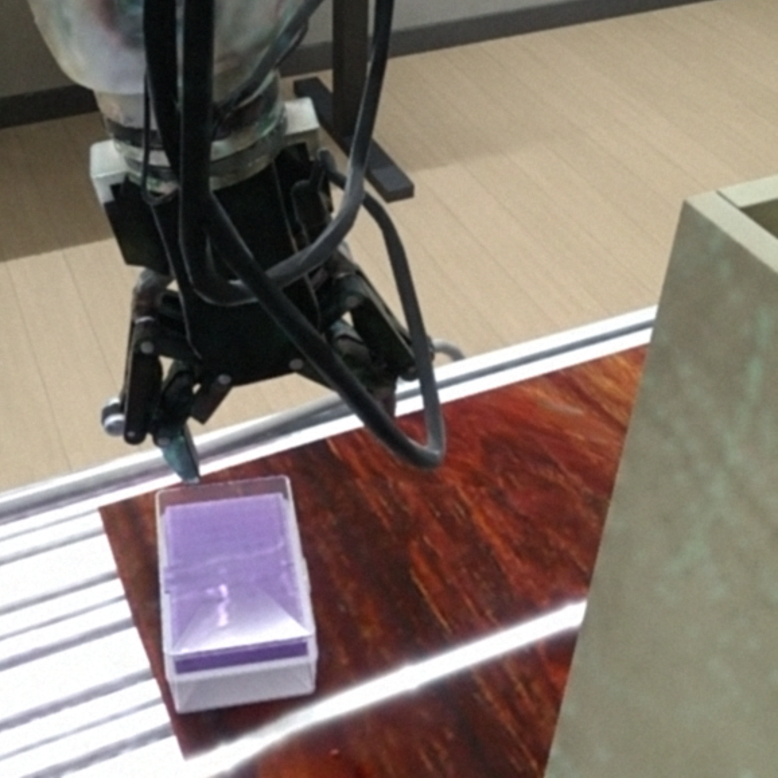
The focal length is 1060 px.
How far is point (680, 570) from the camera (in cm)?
38.8
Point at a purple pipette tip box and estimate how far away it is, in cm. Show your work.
Location: (257, 609)
Edge pixels: (220, 483), (246, 703)
Span in the image = √((246 - 220)² + (703 - 483)²) = 222 px
Real span ≈ 13.4 cm
Distance = focal length · real span / span in the image = 1060 · 13.4 / 222 = 64.0 cm
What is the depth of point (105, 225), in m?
2.35
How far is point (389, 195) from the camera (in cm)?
241.9
